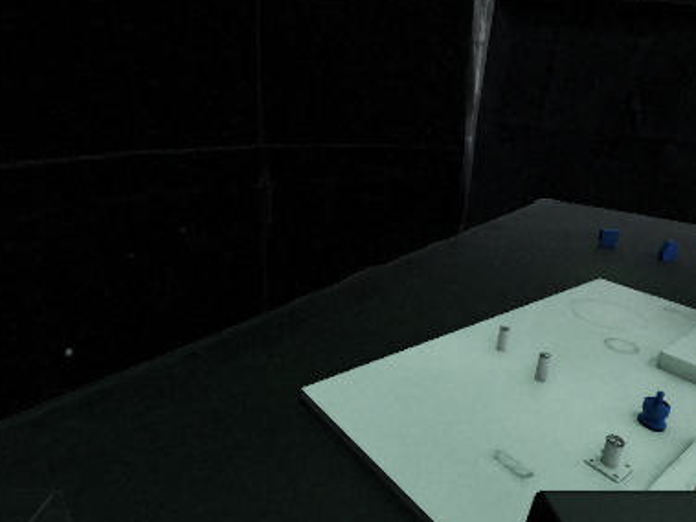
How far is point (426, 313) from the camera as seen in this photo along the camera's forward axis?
16.29 inches

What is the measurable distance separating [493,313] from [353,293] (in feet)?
0.431

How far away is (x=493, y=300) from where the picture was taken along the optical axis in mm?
450

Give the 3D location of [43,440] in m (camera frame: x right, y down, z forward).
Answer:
(-0.161, 0.095, 0.238)

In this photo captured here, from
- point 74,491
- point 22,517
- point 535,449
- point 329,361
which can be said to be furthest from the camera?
point 329,361

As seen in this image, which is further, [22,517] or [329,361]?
[329,361]

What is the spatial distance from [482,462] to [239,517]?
4.82 inches

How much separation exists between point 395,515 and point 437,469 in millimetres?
32

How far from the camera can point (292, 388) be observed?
0.296 meters

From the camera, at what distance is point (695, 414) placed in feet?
0.937

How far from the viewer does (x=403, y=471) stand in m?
0.228

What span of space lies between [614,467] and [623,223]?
68.2 centimetres

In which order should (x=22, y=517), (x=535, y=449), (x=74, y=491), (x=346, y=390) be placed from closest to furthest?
(x=22, y=517) → (x=74, y=491) → (x=535, y=449) → (x=346, y=390)

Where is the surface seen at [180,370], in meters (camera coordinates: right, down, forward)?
(-0.113, 0.074, 0.306)

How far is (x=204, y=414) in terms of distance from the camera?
268mm

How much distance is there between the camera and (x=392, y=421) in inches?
10.31

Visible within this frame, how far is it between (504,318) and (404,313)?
0.085 metres

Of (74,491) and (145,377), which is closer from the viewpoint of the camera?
(74,491)

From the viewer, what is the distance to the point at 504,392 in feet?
0.969

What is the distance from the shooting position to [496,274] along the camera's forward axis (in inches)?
20.44

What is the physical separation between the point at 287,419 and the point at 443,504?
0.099 meters

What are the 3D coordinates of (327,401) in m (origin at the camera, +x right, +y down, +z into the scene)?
(-0.012, 0.085, 0.275)

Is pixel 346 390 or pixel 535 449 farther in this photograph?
pixel 346 390
